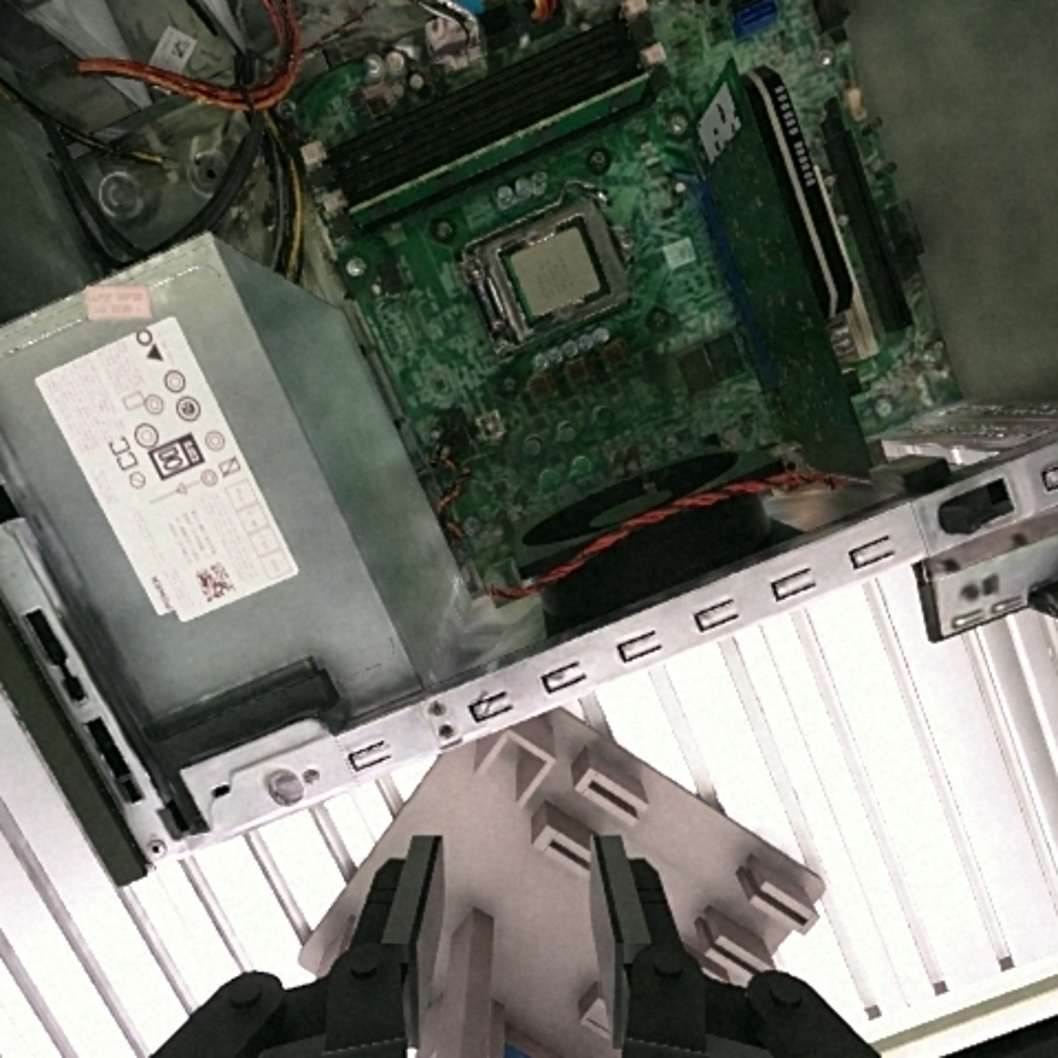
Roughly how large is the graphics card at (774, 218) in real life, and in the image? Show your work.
Real size ~ 15.8 cm
Opposite edges: (724, 68), (861, 476)
Size in the image = sqrt((861 - 724)**2 + (476 - 68)**2) = 430 px
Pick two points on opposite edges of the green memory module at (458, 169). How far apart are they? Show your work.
Real size ~ 13.3 cm
Opposite edges: (355, 217), (645, 85)
Size in the image = sqrt((645 - 355)**2 + (217 - 85)**2) = 319 px
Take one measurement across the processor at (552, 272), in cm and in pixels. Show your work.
Real size ~ 3.8 cm
Opposite edges: (516, 288), (595, 255)
Size in the image = sqrt((595 - 516)**2 + (288 - 255)**2) = 86 px
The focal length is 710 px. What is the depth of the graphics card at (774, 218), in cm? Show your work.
Depth = focal length * real size / size in the image = 710 * 15.8 / 430 = 26.1 cm
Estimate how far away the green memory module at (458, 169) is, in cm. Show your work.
Depth = focal length * real size / size in the image = 710 * 13.3 / 319 = 29.6 cm
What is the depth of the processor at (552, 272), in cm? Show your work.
Depth = focal length * real size / size in the image = 710 * 3.8 / 86 = 31.4 cm
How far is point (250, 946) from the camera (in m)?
0.403
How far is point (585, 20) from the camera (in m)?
0.308
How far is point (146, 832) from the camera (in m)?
0.205
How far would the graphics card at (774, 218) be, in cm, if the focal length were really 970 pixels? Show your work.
Depth = focal length * real size / size in the image = 970 * 15.8 / 430 = 35.6 cm
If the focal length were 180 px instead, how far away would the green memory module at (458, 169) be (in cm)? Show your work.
Depth = focal length * real size / size in the image = 180 * 13.3 / 319 = 7.5 cm
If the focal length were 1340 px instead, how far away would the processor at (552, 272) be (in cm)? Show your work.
Depth = focal length * real size / size in the image = 1340 * 3.8 / 86 = 59.2 cm
